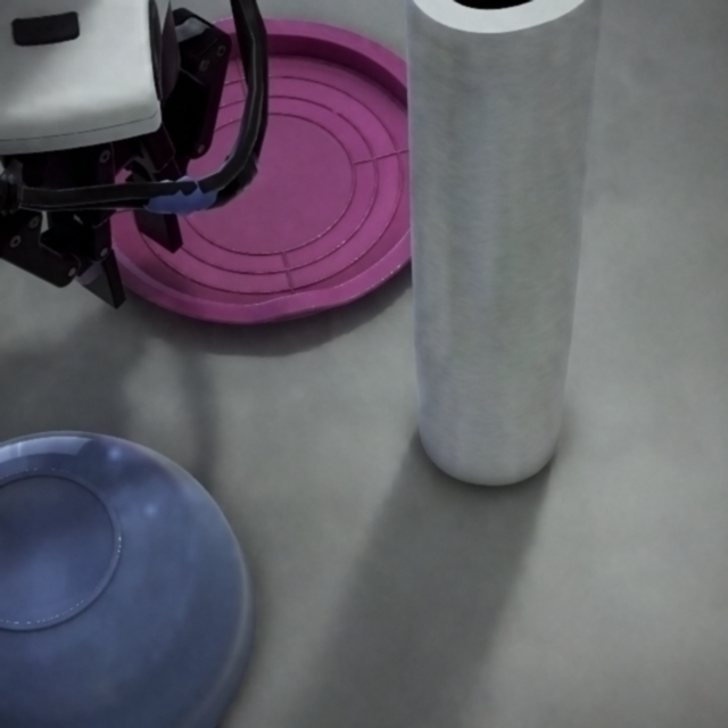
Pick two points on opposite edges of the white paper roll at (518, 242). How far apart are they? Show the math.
Physical span ≈ 6.0 cm
Opposite edges: (410, 242), (581, 242)
Span in the image = 581 − 410 = 171 px
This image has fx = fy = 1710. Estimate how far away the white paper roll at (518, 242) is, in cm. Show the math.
Distance = focal length × physical span ÷ span in the image = 1710 × 6.0 ÷ 171 = 60.0 cm
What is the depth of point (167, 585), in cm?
63.3
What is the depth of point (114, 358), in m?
0.76
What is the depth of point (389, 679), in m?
0.68
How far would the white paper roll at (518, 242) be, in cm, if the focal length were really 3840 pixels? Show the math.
Distance = focal length × physical span ÷ span in the image = 3840 × 6.0 ÷ 171 = 134.7 cm
